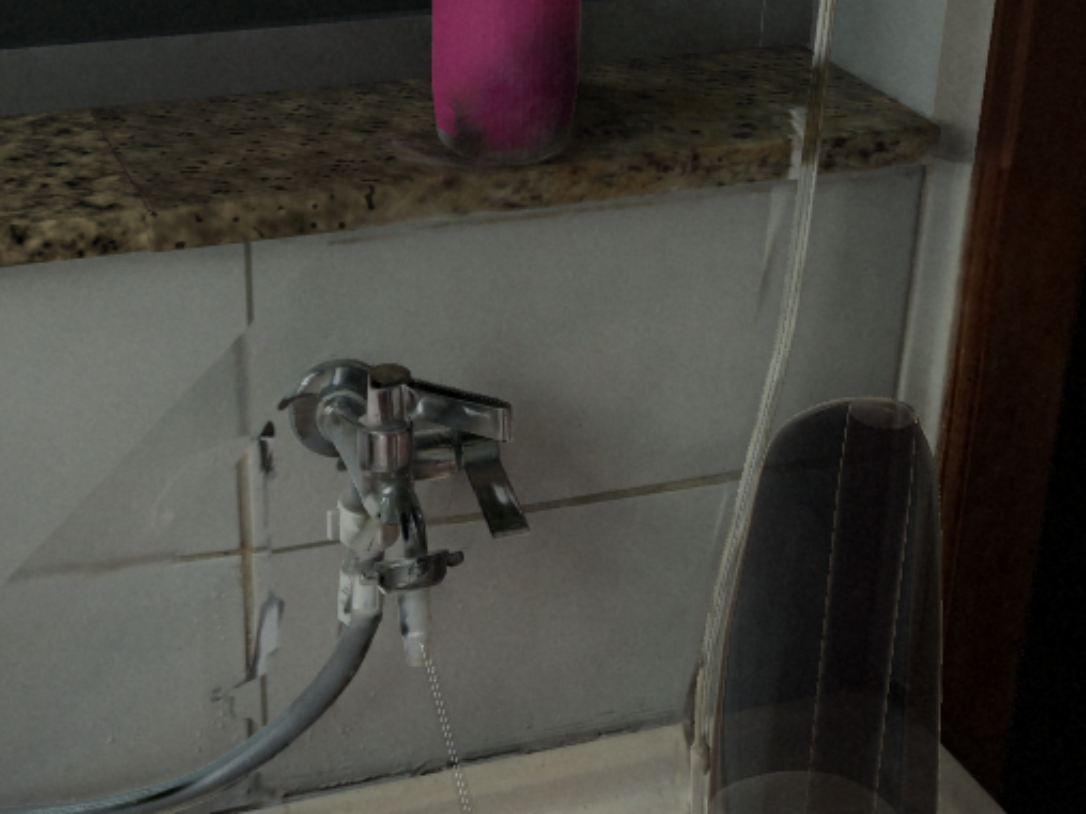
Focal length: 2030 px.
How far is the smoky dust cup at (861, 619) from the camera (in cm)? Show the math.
Actual size ≈ 10.0 cm
Opposite edges: (726, 619), (940, 619)
Size in the image = 940 - 726 = 214 px
Distance = focal length × actual size / size in the image = 2030 × 10.0 / 214 = 94.9 cm
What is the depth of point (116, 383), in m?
0.896
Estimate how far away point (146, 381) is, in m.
0.901
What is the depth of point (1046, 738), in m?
2.108
